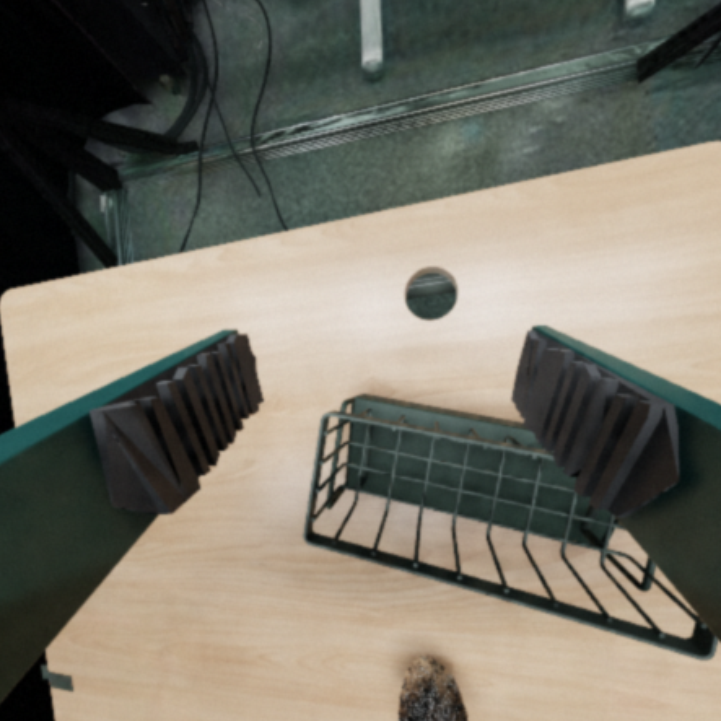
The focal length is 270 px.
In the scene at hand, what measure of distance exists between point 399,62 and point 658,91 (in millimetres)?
753

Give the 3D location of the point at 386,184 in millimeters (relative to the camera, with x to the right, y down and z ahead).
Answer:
(100, -562, 938)

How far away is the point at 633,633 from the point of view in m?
0.118

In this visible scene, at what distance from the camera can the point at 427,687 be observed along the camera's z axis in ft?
0.663

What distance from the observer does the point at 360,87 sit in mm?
977

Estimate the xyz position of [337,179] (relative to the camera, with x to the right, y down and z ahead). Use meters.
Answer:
(-0.060, -0.593, 0.982)

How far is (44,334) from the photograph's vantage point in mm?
381

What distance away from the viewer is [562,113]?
0.813 metres

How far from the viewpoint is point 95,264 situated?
4.032 feet

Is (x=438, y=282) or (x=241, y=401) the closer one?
(x=241, y=401)

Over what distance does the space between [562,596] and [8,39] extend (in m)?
1.865

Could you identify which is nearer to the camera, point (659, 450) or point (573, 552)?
point (659, 450)

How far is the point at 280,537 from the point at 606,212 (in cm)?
43.6

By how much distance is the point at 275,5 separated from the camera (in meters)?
1.068

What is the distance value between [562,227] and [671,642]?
0.940 feet

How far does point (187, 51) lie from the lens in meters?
1.127

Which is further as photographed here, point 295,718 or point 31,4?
point 31,4
